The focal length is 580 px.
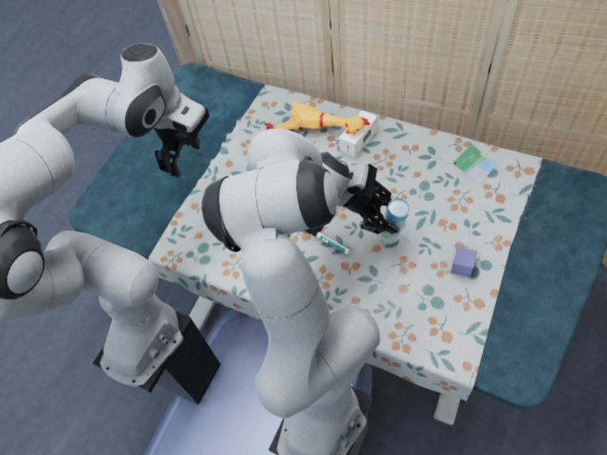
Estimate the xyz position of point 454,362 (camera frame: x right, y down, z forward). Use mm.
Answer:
(361, 325, 1382)

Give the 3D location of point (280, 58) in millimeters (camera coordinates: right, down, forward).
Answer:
(-76, -570, 1943)

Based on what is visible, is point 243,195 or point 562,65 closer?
point 243,195

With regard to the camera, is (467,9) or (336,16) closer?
(467,9)

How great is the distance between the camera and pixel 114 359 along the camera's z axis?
4.533ft

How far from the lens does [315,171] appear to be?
0.863 meters

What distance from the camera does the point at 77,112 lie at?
3.643 ft

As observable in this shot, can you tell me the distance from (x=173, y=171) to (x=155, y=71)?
0.281 m

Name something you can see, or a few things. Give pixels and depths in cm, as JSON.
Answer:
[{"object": "flat packet", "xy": [483, 166], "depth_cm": 167.4}, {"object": "yellow rubber chicken", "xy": [313, 118], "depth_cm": 174.6}, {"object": "blue drink can", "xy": [397, 217], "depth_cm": 141.2}, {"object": "purple cube", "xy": [462, 265], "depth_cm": 146.0}]

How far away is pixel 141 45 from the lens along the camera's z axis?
111.8 centimetres

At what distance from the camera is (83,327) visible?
232.8 centimetres

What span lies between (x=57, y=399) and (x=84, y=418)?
0.143m

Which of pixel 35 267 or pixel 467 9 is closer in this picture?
pixel 35 267

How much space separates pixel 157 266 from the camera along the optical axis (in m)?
1.624

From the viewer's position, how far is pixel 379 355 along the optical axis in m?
1.435

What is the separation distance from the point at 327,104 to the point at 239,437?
42.00 inches

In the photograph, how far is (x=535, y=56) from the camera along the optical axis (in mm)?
1655

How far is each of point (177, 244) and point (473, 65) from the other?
3.383ft
